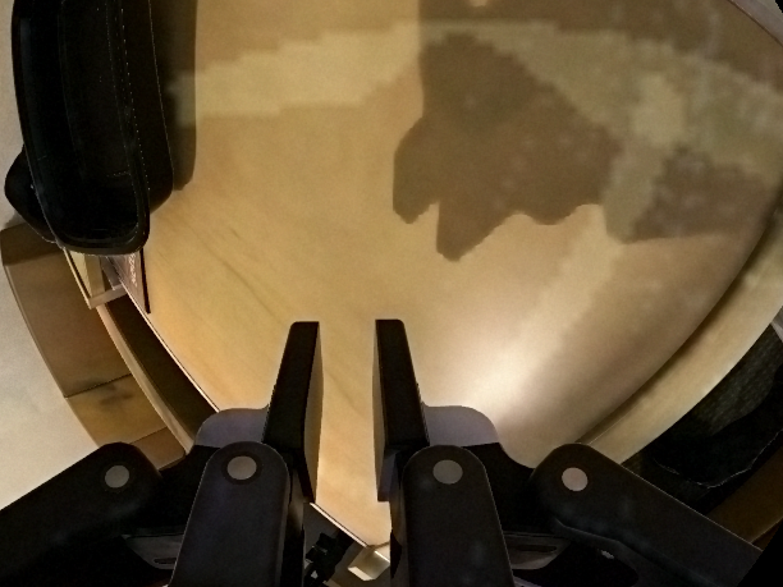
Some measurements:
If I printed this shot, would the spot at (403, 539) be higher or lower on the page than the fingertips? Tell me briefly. In the shot, the spot at (403, 539) appears lower than the fingertips.
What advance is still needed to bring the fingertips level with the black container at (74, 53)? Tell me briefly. Close to 138 mm.
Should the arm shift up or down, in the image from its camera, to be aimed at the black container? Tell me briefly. Up, in the camera frame.
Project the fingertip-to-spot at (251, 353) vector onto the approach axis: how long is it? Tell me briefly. 84 mm or so.
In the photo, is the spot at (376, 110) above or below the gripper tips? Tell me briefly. In the photo, the spot at (376, 110) is above the gripper tips.
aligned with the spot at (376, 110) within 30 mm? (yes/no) no
